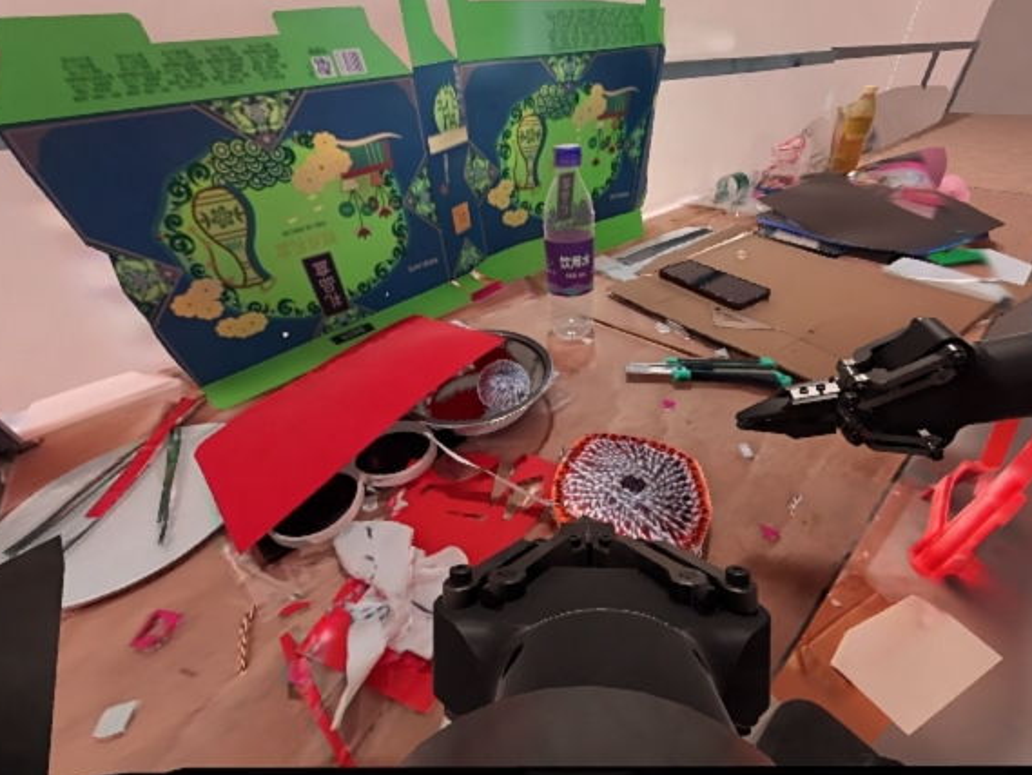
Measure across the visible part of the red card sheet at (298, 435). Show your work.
Actual size: about 29.1 cm
Endpoints: (215, 503), (440, 321)
Size in pixels = sqrt((440 - 215)^2 + (503 - 321)^2) = 289 px
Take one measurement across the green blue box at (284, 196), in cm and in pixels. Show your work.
Actual size: about 81.4 cm
Endpoints: (65, 217), (647, 164)
Size in pixels = sqrt((647 - 65)^2 + (217 - 164)^2) = 584 px
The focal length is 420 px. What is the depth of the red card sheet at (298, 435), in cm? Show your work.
Depth = focal length * actual size / size in pixels = 420 * 29.1 / 289 = 42.3 cm
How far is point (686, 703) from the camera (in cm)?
6.8
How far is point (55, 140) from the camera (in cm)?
35.1
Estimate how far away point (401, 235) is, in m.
0.60
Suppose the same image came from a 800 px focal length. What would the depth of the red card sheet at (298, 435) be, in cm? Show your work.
Depth = focal length * actual size / size in pixels = 800 * 29.1 / 289 = 80.6 cm
